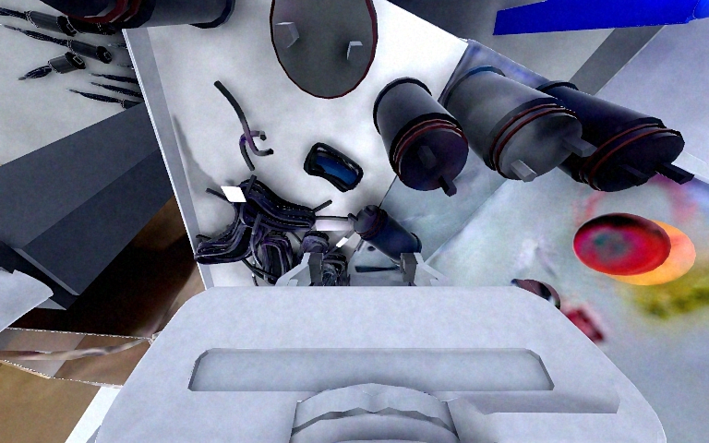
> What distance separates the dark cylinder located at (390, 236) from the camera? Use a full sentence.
Measured from the camera, the dark cylinder located at (390, 236) is 22.4 cm away.
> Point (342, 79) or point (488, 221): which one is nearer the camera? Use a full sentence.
The nearer to the camera, of point (342, 79) and point (488, 221), is point (342, 79).
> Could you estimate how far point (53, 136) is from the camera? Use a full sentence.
Relative to the camera, point (53, 136) sits at a depth of 84.7 cm.
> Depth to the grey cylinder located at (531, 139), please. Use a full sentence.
The range from the camera to the grey cylinder located at (531, 139) is 9.8 cm.
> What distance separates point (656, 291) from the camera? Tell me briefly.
In camera coordinates, point (656, 291) has a depth of 11.7 cm.
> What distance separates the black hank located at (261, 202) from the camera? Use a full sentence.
The depth of the black hank located at (261, 202) is 20.2 cm.
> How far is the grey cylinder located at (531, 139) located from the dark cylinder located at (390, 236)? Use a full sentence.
The real-world distance between the grey cylinder located at (531, 139) and the dark cylinder located at (390, 236) is approximately 14.4 cm.
